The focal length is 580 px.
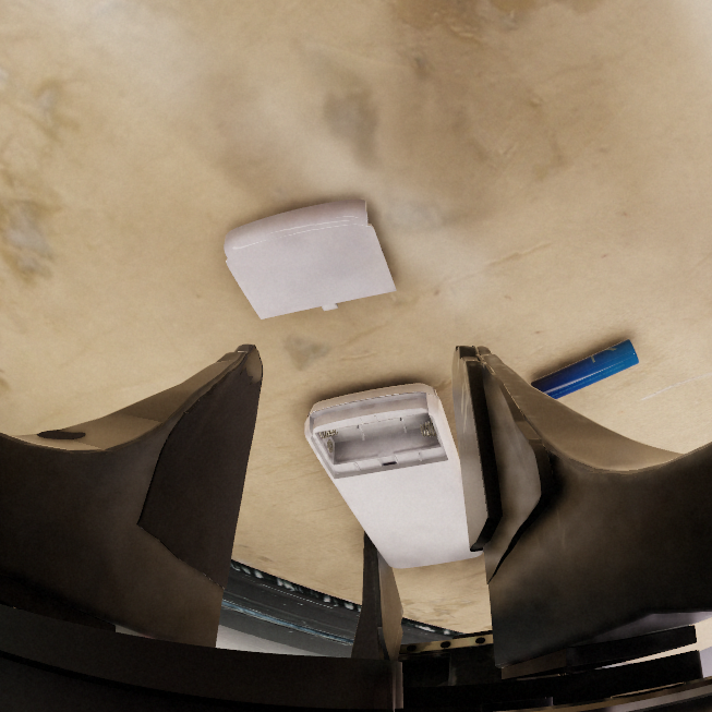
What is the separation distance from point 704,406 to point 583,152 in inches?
6.10

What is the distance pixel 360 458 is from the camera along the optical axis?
0.236 metres

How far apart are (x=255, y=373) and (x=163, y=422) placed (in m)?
0.058

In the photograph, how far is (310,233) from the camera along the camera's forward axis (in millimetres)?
167

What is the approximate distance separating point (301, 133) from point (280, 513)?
0.209 meters

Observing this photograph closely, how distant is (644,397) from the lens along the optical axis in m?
0.231

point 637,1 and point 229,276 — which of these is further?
point 229,276

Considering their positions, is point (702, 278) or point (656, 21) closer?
point (656, 21)

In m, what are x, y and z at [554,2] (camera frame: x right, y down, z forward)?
(0.050, -0.089, 0.121)

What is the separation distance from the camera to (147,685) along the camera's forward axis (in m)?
0.028

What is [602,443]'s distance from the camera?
7.9cm

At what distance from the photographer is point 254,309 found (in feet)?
0.634

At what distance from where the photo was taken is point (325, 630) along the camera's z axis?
0.439m

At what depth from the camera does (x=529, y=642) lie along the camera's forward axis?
0.283ft

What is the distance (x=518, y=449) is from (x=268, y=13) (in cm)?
11.9

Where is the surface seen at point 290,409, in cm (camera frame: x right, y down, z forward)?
(-2.7, 2.2, 23.7)

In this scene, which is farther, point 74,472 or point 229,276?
point 229,276
